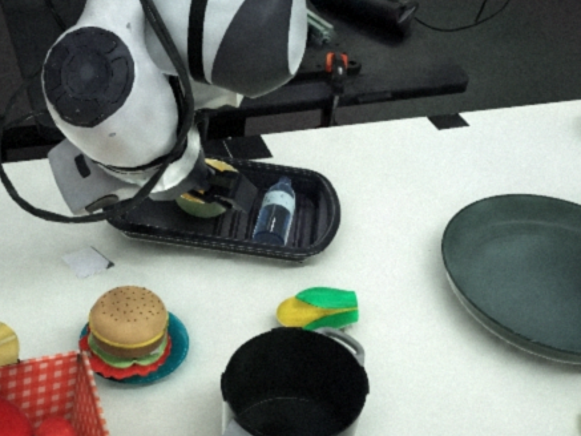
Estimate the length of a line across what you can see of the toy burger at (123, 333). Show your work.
Real size ≈ 7.9 cm
Opposite edges: (119, 287), (128, 377)
Apparent size = sqrt((128 - 119)^2 + (377 - 287)^2) = 90 px
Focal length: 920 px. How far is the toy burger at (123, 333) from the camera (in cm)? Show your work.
Distance from the camera = focal length * real size / apparent size = 920 * 7.9 / 90 = 80.8 cm
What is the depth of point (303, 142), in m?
1.162
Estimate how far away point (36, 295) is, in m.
0.890
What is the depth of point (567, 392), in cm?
87.2
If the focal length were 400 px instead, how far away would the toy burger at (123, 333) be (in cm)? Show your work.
Distance from the camera = focal length * real size / apparent size = 400 * 7.9 / 90 = 35.1 cm
